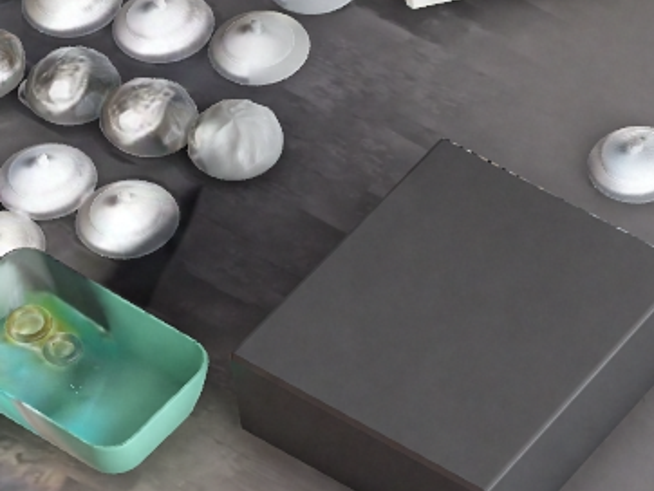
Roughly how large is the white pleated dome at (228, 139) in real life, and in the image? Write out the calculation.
Actual size ≈ 2.8 cm
Opposite edges: (187, 139), (283, 139)
Apparent size = 283 − 187 = 96 px
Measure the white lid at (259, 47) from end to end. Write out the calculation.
Actual size ≈ 3.0 cm
Opposite edges: (209, 47), (308, 47)
Apparent size = 308 − 209 = 99 px
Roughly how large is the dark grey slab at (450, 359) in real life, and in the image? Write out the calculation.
Actual size ≈ 10.6 cm
Opposite edges: (339, 483), (585, 211)
Apparent size = √((585 − 339)² + (483 − 211)²) = 367 px
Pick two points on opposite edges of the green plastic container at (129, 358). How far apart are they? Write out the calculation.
Actual size ≈ 4.7 cm
Opposite edges: (36, 435), (118, 296)
Apparent size = √((118 − 36)² + (435 − 296)²) = 161 px
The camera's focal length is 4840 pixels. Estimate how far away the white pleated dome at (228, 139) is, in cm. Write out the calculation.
Depth = focal length × actual size ÷ apparent size = 4840 × 2.8 ÷ 96 = 141.2 cm
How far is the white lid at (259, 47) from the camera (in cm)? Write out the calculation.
Depth = focal length × actual size ÷ apparent size = 4840 × 3.0 ÷ 99 = 146.7 cm
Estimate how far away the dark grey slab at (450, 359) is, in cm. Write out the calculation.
Depth = focal length × actual size ÷ apparent size = 4840 × 10.6 ÷ 367 = 139.8 cm
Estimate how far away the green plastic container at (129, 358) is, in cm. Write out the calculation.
Depth = focal length × actual size ÷ apparent size = 4840 × 4.7 ÷ 161 = 141.3 cm
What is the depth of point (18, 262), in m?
1.398
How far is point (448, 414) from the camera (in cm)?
134.0
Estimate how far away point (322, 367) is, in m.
1.350
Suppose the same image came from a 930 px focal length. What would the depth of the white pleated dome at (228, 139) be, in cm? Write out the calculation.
Depth = focal length × actual size ÷ apparent size = 930 × 2.8 ÷ 96 = 27.1 cm
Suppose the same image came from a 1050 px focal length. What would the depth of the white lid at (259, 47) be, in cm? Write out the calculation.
Depth = focal length × actual size ÷ apparent size = 1050 × 3.0 ÷ 99 = 31.8 cm
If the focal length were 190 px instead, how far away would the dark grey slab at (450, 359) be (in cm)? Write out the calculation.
Depth = focal length × actual size ÷ apparent size = 190 × 10.6 ÷ 367 = 5.5 cm
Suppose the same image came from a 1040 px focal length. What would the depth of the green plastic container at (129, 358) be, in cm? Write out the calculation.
Depth = focal length × actual size ÷ apparent size = 1040 × 4.7 ÷ 161 = 30.4 cm
